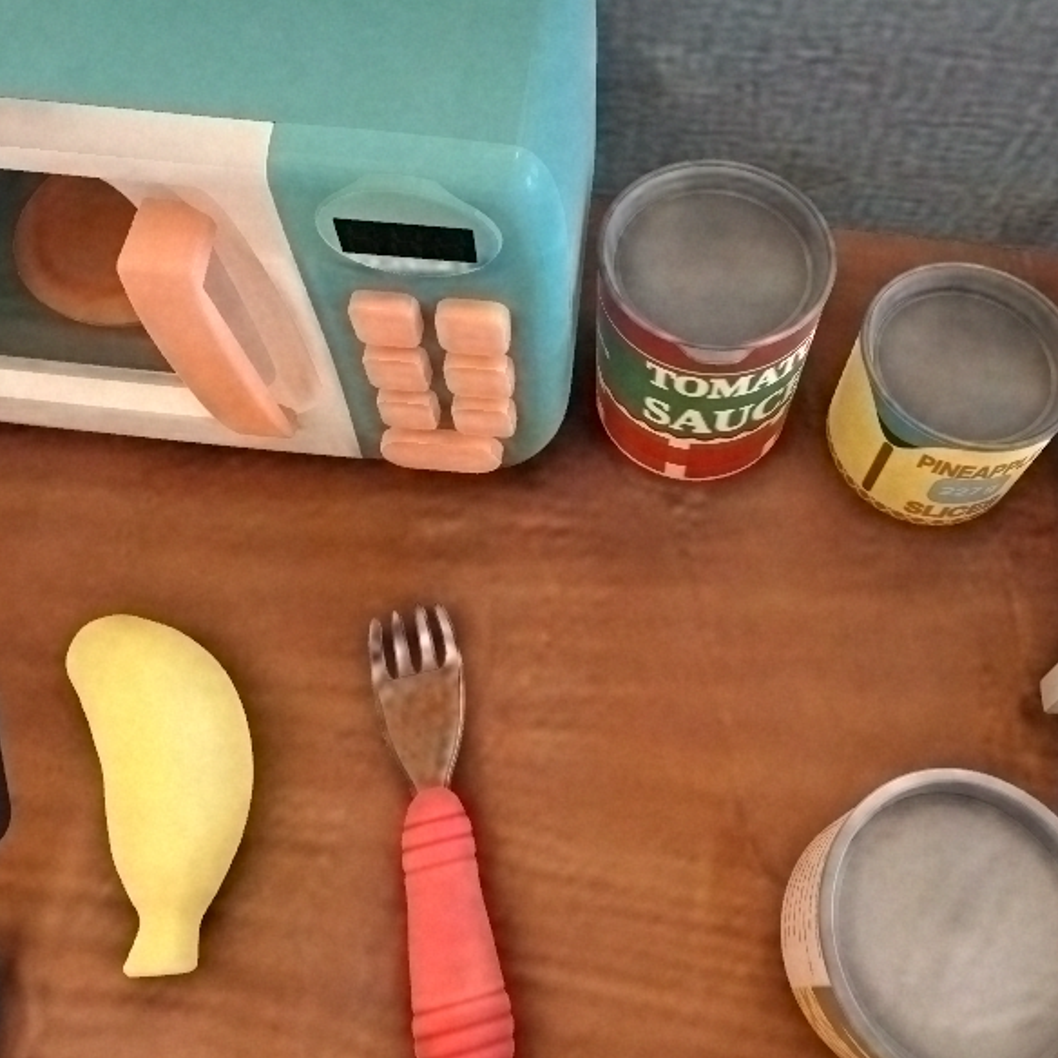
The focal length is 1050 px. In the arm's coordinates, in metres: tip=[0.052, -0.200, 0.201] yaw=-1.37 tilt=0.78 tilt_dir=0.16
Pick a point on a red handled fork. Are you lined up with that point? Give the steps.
Red handled fork: pixel (462, 970)
Spot straight below the gripper: (575, 928)
Gap right in the picture ≈ -0.027 m
Gap up in the picture ≈ -0.010 m
Picture right, in the arm's axes = (cos(yaw), sin(yaw)) = (cos(-1.37), sin(-1.37)) = (0.199, -0.980)
Picture up, in the arm's axes = (-sin(yaw), cos(yaw)) = (0.980, 0.199)
Move = gap right × picture right + gap up × picture up = -0.027 × (0.199, -0.980) + (-0.010) × (0.980, 0.199) = (-0.015, 0.024) m
Target = tip + move = (0.052, -0.200) + (-0.015, 0.024) = (0.037, -0.176) m
Length of the move = √((-0.015)² + 0.024²) = 0.028 m
Lined up (within 0.02 m)? 0.028 ≥ 0.02, so no
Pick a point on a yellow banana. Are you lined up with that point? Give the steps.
Yellow banana: pixel (160, 678)
Spot straight below the gripper: (575, 928)
Gap right in the picture ≈ -0.111 m
Gap up in the picture ≈ 0.056 m
Picture right, in the arm's axes = (cos(yaw), sin(yaw)) = (cos(-1.37), sin(-1.37)) = (0.199, -0.980)
Picture up, in the arm's axes = (-sin(yaw), cos(yaw)) = (0.980, 0.199)
Move = gap right × picture right + gap up × picture up = -0.111 × (0.199, -0.980) + 0.056 × (0.980, 0.199) = (0.033, 0.120) m
Target = tip + move = (0.052, -0.200) + (0.033, 0.120) = (0.085, -0.080) m
Length of the move = √(0.033² + 0.120²) = 0.124 m
Lined up (within 0.02 m)? 0.124 ≥ 0.02, so no
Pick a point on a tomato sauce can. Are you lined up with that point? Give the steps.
Tomato sauce can: pixel (649, 394)
Spot straight below the gripper: (575, 928)
Gap right in the picture ≈ 0.017 m
Gap up in the picture ≈ 0.134 m
Picture right, in the arm's axes = (cos(yaw), sin(yaw)) = (cos(-1.37), sin(-1.37)) = (0.199, -0.980)
Picture up, in the arm's axes = (-sin(yaw), cos(yaw)) = (0.980, 0.199)
Move = gap right × picture right + gap up × picture up = 0.017 × (0.199, -0.980) + 0.134 × (0.980, 0.199) = (0.135, 0.010) m
Target = tip + move = (0.052, -0.200) + (0.135, 0.010) = (0.187, -0.190) m
Length of the move = √(0.135² + 0.010²) = 0.135 m
Lined up (within 0.02 m)? 0.135 ≥ 0.02, so no
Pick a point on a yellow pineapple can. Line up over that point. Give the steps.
Yellow pineapple can: pixel (917, 490)
Spot straight below the gripper: (575, 928)
Gap right in the picture ≈ 0.099 m
Gap up in the picture ≈ 0.118 m
Picture right, in the arm's axes = (cos(yaw), sin(yaw)) = (cos(-1.37), sin(-1.37)) = (0.199, -0.980)
Picture up, in the arm's axes = (-sin(yaw), cos(yaw)) = (0.980, 0.199)
Move = gap right × picture right + gap up × picture up = 0.099 × (0.199, -0.980) + 0.118 × (0.980, 0.199) = (0.135, -0.074) m
Target = tip + move = (0.052, -0.200) + (0.135, -0.074) = (0.187, -0.274) m
Length of the move = √(0.135² + (-0.074)²) = 0.154 m
Lined up to begin with (within 0.02 m)? 0.154 ≥ 0.02, so no
